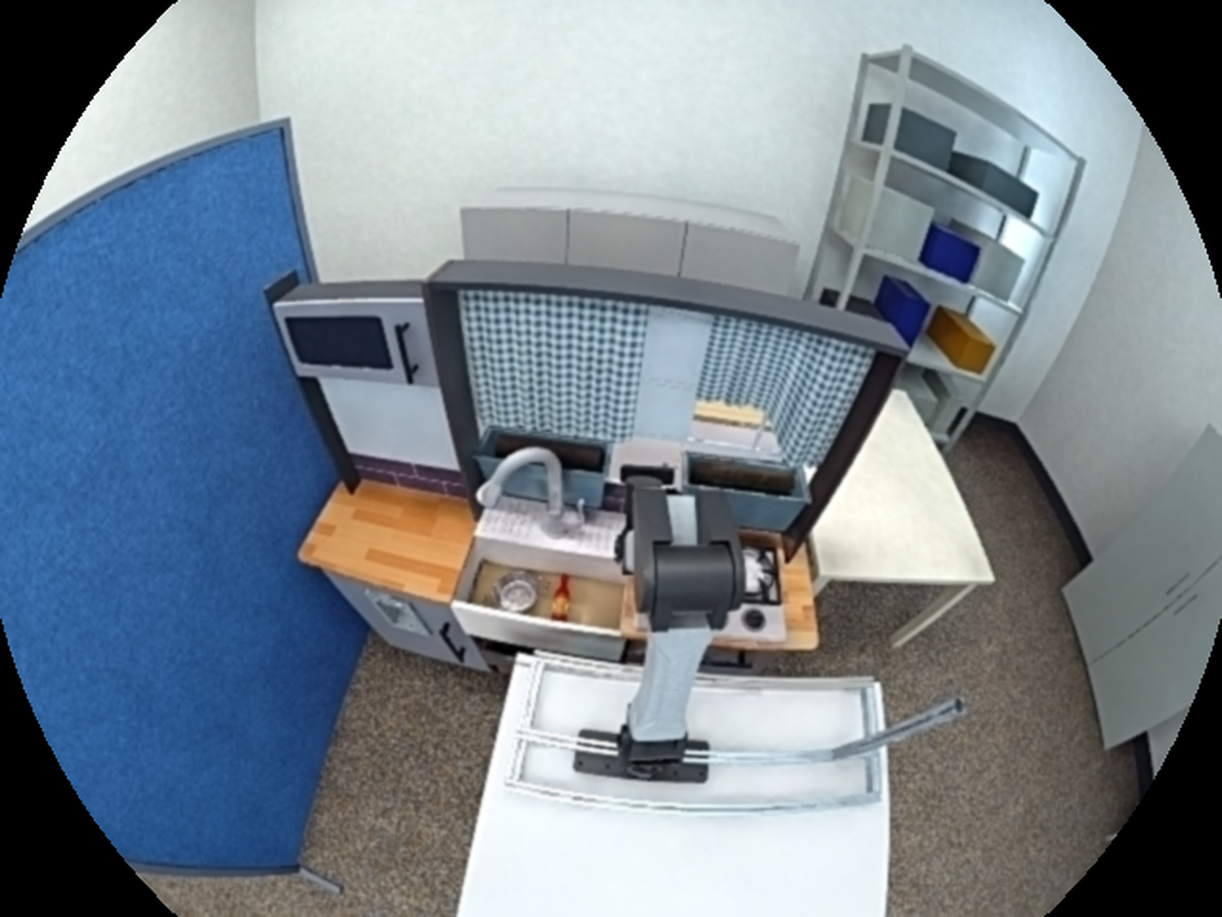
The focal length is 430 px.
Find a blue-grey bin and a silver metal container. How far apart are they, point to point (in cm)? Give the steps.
Blue-grey bin: pixel (770, 514), depth ≈ 81.8 cm
Silver metal container: pixel (526, 589), depth ≈ 88.5 cm
Difference across the image ≈ 52.4 cm
Depth difference = 88.5 − 81.8 = 6.7 cm
Straight-line distance = √(difference across the image² + depth difference²) = √(52.4² + 6.7²) = 52.8 cm
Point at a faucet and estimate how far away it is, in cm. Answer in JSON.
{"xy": [485, 495], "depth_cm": 71.6}
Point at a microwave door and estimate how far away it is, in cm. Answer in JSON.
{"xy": [344, 327], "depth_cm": 57.6}
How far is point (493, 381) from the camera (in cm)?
70.1
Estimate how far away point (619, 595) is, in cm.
89.6
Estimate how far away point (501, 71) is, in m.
1.337
